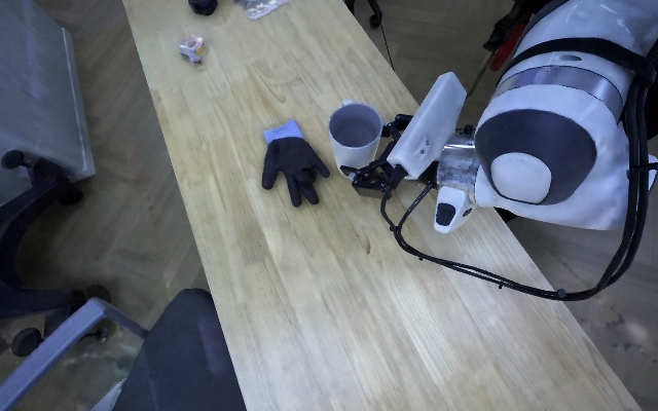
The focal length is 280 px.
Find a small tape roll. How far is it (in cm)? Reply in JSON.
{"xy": [193, 52], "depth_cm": 66.1}
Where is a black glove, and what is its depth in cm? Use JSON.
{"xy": [301, 173], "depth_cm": 52.9}
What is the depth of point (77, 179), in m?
1.391
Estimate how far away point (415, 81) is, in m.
1.439
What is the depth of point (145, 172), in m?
1.389
